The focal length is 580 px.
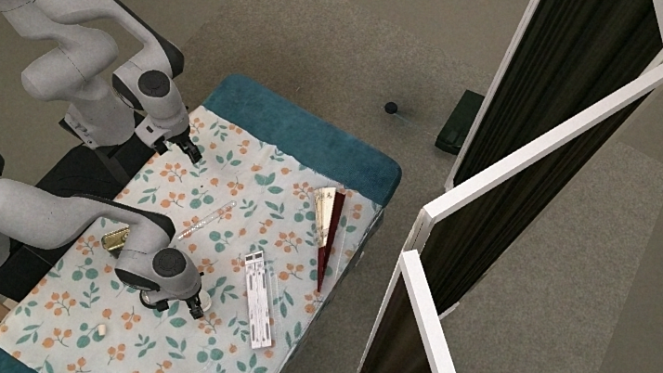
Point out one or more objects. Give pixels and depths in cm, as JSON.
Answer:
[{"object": "long white bar", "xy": [256, 303], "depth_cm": 169.3}]

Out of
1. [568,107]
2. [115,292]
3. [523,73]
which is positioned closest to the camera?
[568,107]

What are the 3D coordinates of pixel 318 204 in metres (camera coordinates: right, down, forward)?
(-0.037, 0.056, 1.815)

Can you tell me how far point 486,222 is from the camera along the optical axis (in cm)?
101.3

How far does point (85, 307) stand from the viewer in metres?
1.70

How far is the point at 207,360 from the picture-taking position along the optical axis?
1.64 m

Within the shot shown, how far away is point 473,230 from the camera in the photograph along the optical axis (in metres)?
1.00

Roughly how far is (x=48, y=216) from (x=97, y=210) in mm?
116

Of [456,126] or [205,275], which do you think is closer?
[205,275]

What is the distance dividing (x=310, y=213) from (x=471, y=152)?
0.74 metres

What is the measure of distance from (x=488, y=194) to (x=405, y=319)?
0.22 metres

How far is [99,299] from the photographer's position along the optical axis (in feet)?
5.62

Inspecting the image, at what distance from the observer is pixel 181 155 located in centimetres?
190.4

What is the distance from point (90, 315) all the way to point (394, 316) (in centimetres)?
113.0

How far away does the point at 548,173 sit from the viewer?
0.97 m

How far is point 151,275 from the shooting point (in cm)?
136.2

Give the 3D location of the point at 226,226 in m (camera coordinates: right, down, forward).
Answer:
(-0.318, 0.122, 1.804)

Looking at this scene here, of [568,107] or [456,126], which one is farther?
[456,126]
